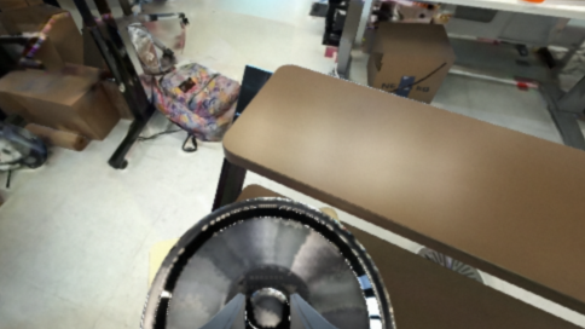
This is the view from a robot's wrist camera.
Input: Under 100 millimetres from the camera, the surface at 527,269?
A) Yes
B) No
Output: B)
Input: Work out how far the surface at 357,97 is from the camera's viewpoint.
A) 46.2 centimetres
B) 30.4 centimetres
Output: B)
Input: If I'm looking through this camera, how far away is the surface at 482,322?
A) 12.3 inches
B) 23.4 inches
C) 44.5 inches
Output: A)
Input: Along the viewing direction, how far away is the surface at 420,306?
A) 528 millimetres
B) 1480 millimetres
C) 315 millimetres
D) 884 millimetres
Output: C)
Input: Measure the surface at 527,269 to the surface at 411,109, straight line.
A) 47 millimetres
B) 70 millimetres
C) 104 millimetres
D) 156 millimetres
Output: D)
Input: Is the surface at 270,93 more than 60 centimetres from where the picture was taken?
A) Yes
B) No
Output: B)
